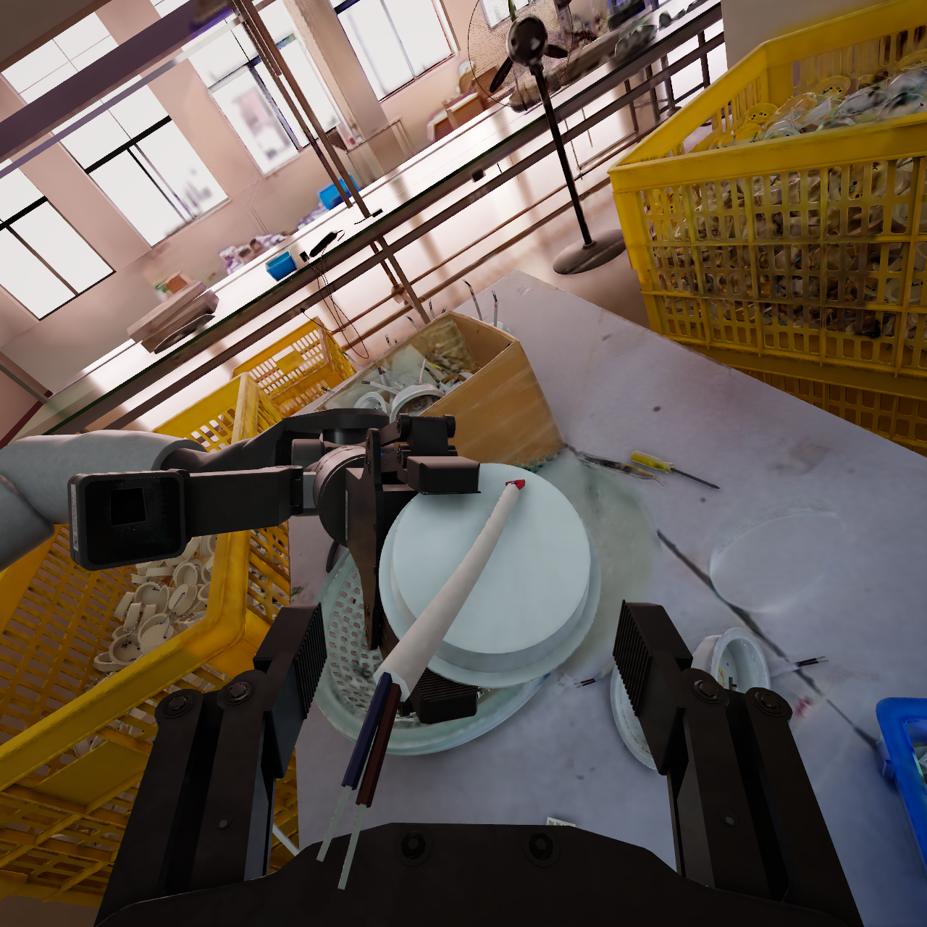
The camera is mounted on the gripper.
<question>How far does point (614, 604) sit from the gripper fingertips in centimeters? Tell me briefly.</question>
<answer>My estimate: 34.9 cm.</answer>
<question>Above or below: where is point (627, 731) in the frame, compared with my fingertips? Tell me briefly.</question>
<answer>In the frame, point (627, 731) is below the fingertips.</answer>
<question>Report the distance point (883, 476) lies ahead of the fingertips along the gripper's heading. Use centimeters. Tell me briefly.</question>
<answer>Looks like 26.9 cm.</answer>
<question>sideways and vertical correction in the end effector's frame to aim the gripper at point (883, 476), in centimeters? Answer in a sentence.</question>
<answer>It's 34.1 cm to the right and 8.6 cm down in the gripper's frame.</answer>
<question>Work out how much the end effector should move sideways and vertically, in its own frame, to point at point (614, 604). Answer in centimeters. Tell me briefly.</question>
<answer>It's 13.1 cm to the right and 20.3 cm down.</answer>
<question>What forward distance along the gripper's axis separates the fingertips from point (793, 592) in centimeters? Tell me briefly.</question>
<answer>20.8 cm in the pointing direction.</answer>
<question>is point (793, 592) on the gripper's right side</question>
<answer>Yep</answer>
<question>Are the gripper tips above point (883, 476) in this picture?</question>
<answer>Nope.</answer>
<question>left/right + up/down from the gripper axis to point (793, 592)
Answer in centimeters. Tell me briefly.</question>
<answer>Move 24.9 cm to the right and 15.5 cm down.</answer>
